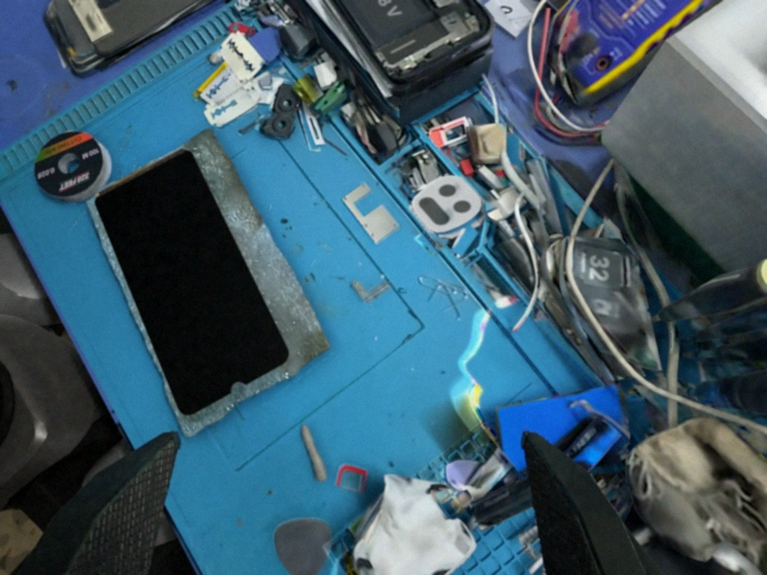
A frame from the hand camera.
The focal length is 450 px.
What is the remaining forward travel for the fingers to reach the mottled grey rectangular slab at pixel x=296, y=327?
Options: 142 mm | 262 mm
142 mm
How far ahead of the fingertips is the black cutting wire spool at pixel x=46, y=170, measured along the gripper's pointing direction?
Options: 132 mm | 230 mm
230 mm
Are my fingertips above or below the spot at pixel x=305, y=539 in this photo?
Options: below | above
above
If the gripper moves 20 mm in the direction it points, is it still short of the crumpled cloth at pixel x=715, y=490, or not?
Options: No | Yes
Yes
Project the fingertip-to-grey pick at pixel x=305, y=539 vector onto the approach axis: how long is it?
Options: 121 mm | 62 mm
62 mm
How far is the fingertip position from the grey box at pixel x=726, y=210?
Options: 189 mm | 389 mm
189 mm
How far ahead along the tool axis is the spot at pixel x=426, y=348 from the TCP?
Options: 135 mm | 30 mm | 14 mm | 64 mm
135 mm
